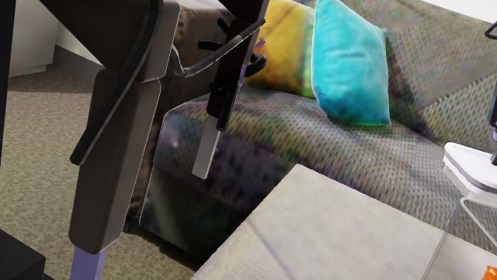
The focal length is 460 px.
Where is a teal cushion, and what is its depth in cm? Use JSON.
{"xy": [345, 88], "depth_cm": 102.1}
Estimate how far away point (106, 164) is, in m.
0.218
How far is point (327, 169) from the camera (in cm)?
89.3
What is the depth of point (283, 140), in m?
0.934
